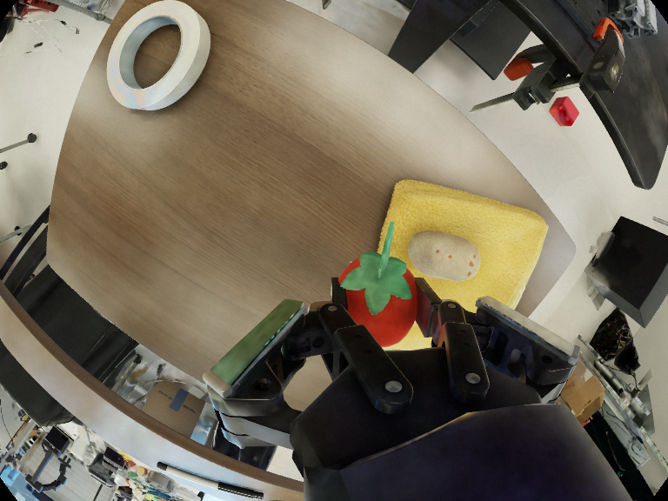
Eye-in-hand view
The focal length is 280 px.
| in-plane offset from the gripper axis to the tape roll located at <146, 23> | left 20.5 cm and up 23.7 cm |
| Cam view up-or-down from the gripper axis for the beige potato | up |
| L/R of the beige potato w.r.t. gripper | right |
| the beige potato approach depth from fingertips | 3.4 cm |
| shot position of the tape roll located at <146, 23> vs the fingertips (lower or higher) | higher |
